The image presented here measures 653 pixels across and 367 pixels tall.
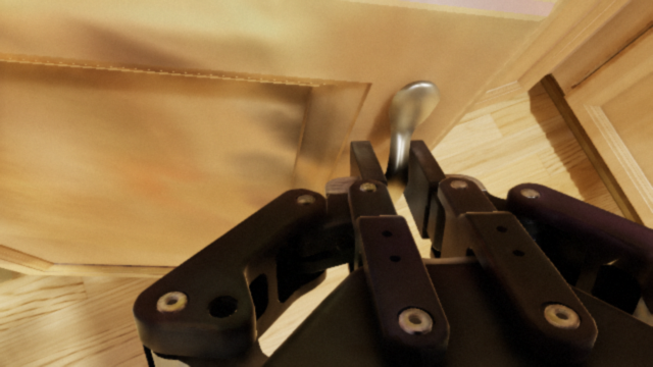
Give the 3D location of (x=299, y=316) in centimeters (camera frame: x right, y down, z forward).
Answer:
(-4.6, 22.4, 75.2)

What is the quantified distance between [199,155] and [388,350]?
168 mm

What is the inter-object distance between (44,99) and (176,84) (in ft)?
0.181

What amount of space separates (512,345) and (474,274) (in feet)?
0.064

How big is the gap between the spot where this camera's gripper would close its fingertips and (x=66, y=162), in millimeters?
169

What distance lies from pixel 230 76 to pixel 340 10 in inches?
2.03

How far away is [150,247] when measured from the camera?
18.00 inches

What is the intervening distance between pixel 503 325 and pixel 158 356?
0.067 metres

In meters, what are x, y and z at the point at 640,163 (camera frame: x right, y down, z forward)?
(0.525, -0.033, 0.746)

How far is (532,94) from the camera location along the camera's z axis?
0.968m

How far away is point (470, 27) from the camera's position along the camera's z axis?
0.114 m

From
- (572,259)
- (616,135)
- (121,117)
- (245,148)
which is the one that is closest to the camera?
(572,259)

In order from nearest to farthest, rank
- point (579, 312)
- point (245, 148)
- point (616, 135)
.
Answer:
point (579, 312) < point (245, 148) < point (616, 135)

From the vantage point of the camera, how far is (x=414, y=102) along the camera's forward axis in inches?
5.59

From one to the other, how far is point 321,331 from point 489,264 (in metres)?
0.038

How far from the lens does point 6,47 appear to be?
4.86 inches

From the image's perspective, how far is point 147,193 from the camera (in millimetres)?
282

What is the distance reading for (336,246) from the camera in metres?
0.128

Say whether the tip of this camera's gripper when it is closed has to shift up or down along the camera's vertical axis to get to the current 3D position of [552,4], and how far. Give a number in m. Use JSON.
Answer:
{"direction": "up", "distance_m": 0.037}

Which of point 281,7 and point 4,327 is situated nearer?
point 281,7

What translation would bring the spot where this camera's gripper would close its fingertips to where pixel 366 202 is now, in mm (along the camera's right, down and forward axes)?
(-13, 12, -54)

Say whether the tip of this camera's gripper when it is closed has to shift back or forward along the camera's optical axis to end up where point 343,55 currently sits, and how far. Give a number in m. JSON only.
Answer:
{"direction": "back", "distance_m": 0.050}

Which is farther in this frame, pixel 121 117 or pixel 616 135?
pixel 616 135

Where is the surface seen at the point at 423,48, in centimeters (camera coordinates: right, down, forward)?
(2.7, -3.7, 12.2)

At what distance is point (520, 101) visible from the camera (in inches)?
37.69

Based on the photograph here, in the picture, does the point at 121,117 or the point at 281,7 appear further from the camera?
the point at 121,117

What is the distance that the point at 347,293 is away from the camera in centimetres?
9.3
